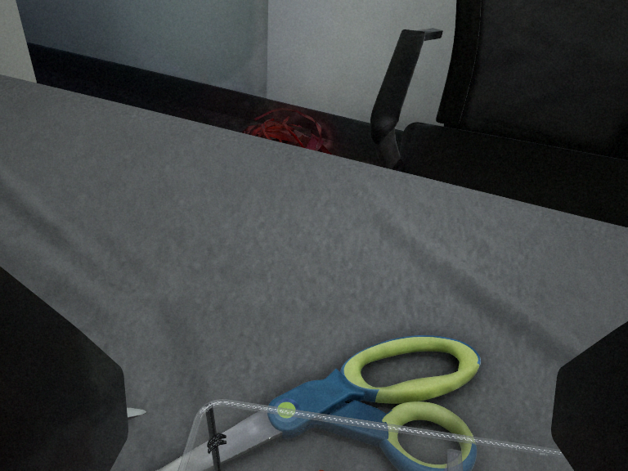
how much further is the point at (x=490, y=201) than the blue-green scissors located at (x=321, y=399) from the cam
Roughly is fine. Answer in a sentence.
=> Subtracting the depth of the blue-green scissors located at (x=321, y=399) from that of the point at (x=490, y=201) gives 0.17 metres.
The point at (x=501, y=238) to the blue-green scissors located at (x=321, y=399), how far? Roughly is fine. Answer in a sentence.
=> The point at (x=501, y=238) and the blue-green scissors located at (x=321, y=399) are 0.21 metres apart.
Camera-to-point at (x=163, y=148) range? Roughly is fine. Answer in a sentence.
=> In this image, the depth of the point at (x=163, y=148) is roughly 0.49 metres.
